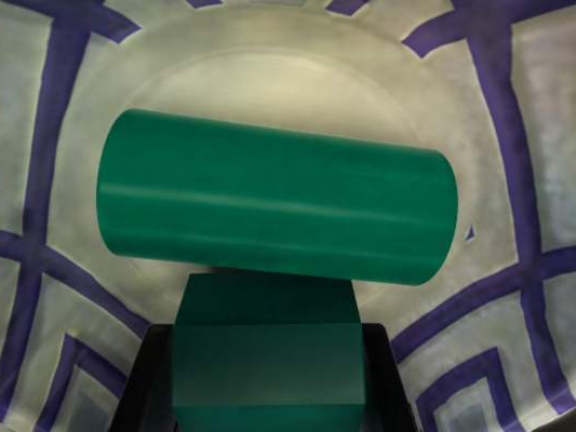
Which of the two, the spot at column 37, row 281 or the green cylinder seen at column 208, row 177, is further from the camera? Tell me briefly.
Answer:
The spot at column 37, row 281 is further away.
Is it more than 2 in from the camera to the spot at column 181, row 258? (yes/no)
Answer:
Yes.
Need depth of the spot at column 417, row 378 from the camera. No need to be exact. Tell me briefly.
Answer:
Roughly 4 in from the viewpoint.
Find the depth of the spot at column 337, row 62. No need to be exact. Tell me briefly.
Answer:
It's about 3 in away.
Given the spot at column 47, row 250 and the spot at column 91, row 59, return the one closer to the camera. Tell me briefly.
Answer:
The closer one is the spot at column 91, row 59.
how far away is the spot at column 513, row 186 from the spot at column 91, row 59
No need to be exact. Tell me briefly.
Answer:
3 in or so.
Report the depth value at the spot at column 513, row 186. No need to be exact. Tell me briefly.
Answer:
It's about 3 in away.
